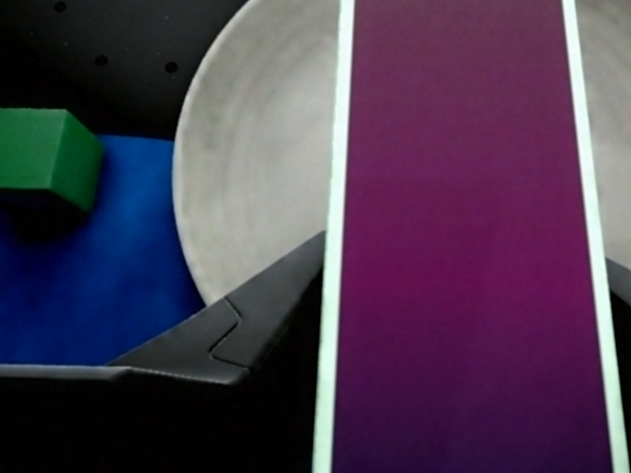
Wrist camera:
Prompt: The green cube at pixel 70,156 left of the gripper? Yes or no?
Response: Yes.

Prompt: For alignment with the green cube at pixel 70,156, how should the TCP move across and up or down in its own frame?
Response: Left by 12.1cm; down by 1.2cm.

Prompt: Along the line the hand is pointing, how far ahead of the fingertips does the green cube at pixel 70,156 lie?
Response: 9.1cm.

